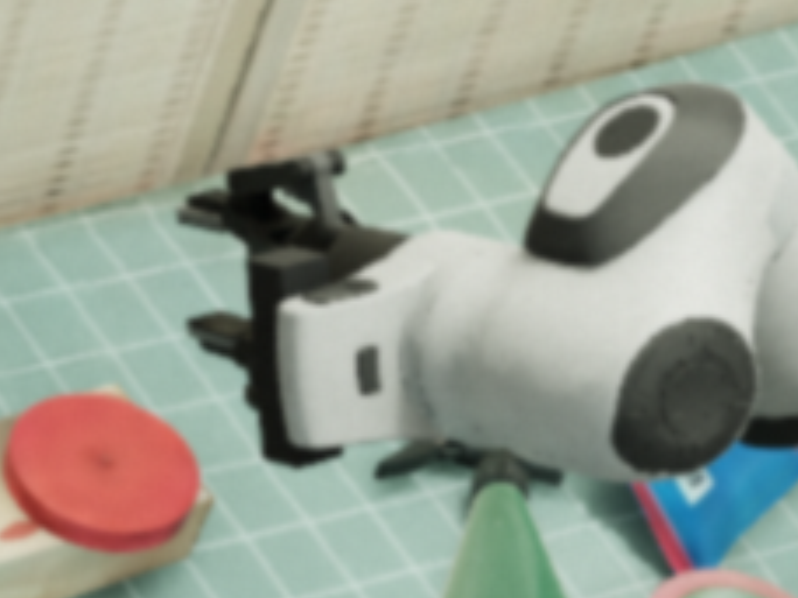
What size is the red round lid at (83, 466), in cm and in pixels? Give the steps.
True size ≈ 9.6 cm
Edges: (7, 441), (192, 503)
Size in pixels = √((192 - 7)² + (503 - 441)²) = 195 px
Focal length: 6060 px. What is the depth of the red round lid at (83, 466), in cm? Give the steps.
Distance = focal length × true size / size in pixels = 6060 × 9.6 / 195 = 298.3 cm
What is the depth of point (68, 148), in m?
3.238
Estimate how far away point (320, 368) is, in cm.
257.4
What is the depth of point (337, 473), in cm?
314.7
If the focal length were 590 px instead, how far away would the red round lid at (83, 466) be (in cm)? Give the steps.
Distance = focal length × true size / size in pixels = 590 × 9.6 / 195 = 29.0 cm
